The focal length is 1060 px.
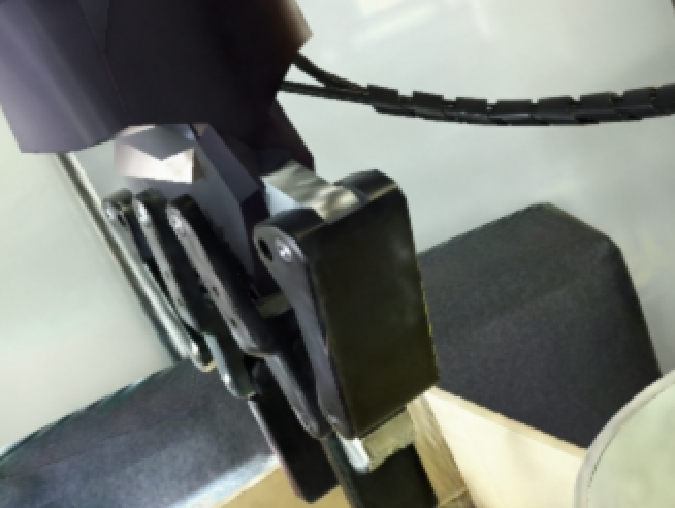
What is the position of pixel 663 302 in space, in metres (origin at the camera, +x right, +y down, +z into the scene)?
(0.579, 0.084, 1.824)

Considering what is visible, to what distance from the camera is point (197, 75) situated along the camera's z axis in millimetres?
236

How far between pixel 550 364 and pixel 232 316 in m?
1.175

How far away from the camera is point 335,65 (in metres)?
1.633

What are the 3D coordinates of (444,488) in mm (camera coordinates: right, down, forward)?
(41, 90, 401)

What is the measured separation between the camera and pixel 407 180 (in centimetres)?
169.5

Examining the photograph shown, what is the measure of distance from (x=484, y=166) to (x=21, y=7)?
1508 millimetres

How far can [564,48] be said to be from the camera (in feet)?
5.513

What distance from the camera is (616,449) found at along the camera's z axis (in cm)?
20.6

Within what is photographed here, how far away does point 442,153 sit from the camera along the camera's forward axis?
5.553 feet

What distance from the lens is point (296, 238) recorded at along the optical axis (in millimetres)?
215

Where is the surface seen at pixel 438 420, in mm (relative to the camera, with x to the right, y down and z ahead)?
(37, 61, 387)

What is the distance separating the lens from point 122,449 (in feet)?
4.506

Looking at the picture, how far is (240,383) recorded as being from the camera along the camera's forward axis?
1.008 ft
